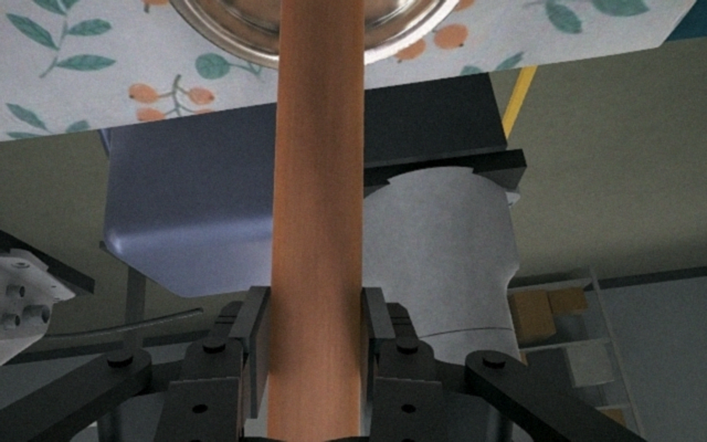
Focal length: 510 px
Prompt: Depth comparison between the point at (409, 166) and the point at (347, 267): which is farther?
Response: point at (409, 166)

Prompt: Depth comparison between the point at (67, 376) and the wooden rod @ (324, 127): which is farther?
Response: wooden rod @ (324, 127)

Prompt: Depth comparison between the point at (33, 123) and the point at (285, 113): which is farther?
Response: point at (33, 123)

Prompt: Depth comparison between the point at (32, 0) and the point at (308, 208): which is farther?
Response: point at (32, 0)

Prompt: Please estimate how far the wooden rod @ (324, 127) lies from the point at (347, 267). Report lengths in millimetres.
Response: 41

